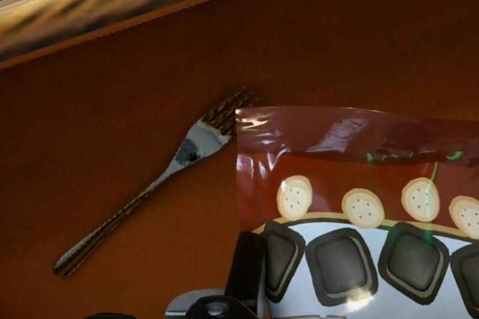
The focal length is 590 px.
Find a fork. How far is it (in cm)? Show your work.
Location: (192, 149)
Edge pixels: (53, 271), (215, 128)
Size in pixels = √((215 - 53)² + (271 - 128)²) = 216 px
Physical size ≈ 14.4 cm
Depth = focal length · physical size / size in pixels = 590 · 14.4 / 216 = 39.3 cm
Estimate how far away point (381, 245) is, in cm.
14.3
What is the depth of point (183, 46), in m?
0.35
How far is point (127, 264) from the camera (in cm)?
38.7
